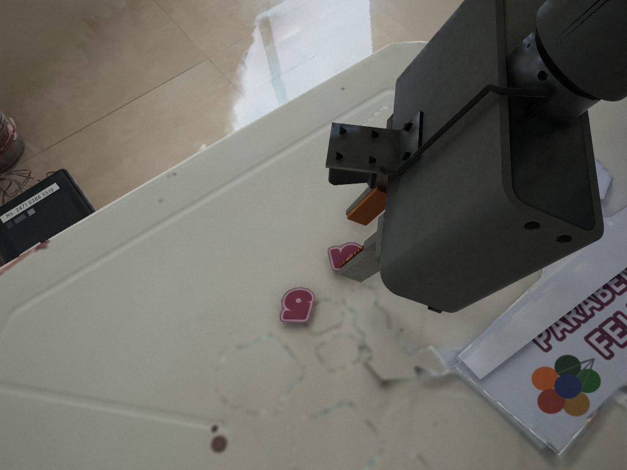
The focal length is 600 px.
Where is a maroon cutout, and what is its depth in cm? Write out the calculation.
Pixel: (297, 297)
Endpoints: (281, 303), (312, 306)
Apparent size = sqrt((312 - 281)^2 + (306 - 303)^2) = 31 px
Real size: about 2.0 cm
Distance = focal length * real size / apparent size = 600 * 2.0 / 31 = 38.7 cm
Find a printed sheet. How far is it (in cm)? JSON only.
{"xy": [585, 343], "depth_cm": 33.8}
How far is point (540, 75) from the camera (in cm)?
22.1
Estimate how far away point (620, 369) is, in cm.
32.8
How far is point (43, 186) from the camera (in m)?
1.107
